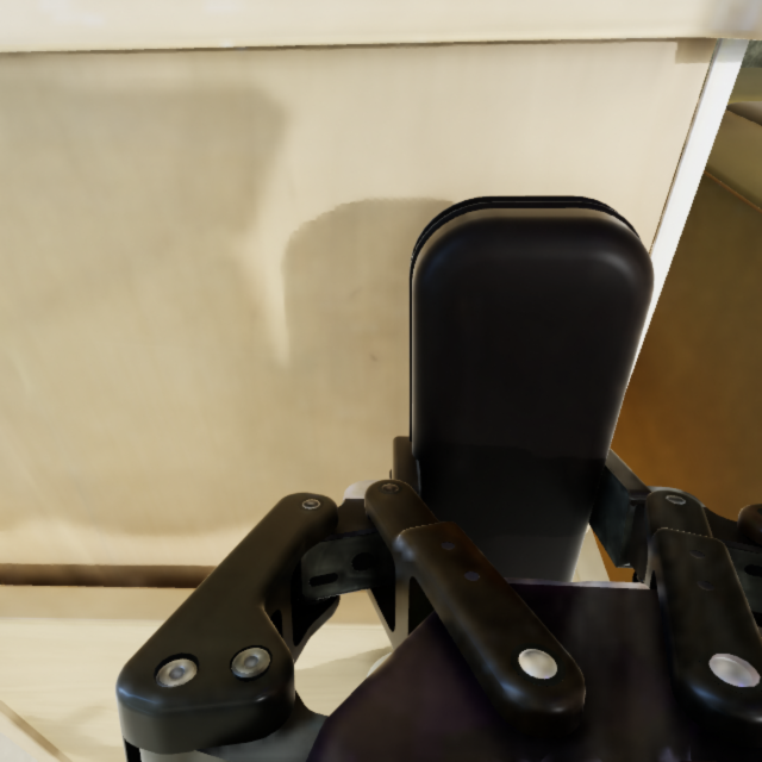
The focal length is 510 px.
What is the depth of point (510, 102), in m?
0.149
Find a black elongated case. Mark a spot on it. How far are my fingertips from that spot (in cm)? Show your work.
Where the fingertips would meet: pixel (493, 460), depth ≈ 16.9 cm
Black elongated case: pixel (543, 322), depth ≈ 11.5 cm
Ahead = object depth - fingertip depth = 11.5 - 16.9 = -5.4 cm
Right of the fingertips ≈ -0.1 cm
Down from the fingertips ≈ -3.9 cm
Distance = √(ahead² + right² + down²) = √((-5.4)² + (-0.1)² + (-3.9)²) = 6.7 cm
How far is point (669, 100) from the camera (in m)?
0.148
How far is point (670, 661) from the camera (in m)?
0.072
